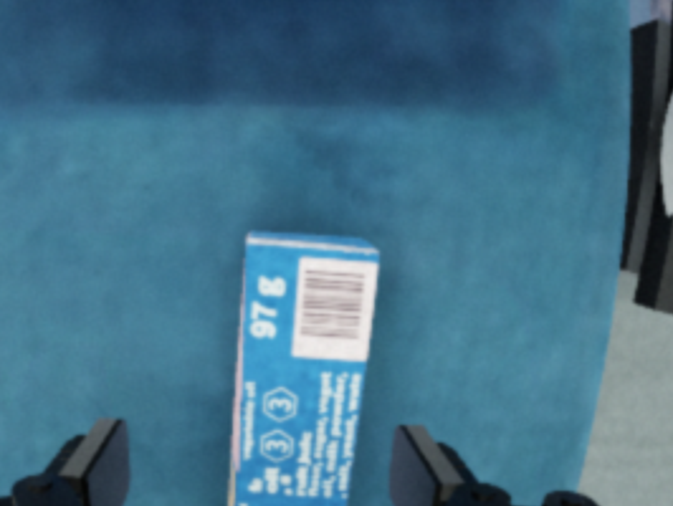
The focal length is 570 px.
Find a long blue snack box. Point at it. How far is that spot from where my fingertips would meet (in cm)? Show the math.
Where the fingertips would meet: pixel (260, 454), depth ≈ 15.2 cm
Long blue snack box: pixel (335, 297), depth ≈ 20.4 cm
Forward = object depth - fingertip depth = 20.4 - 15.2 = 5.2 cm
Right of the fingertips ≈ 2.6 cm
Down from the fingertips ≈ -4.6 cm
Distance = √(forward² + right² + down²) = √(5.2² + 2.6² + (-4.6)²) = 7.4 cm
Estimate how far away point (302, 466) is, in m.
0.220
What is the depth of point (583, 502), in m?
0.098
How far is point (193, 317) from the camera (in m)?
0.251
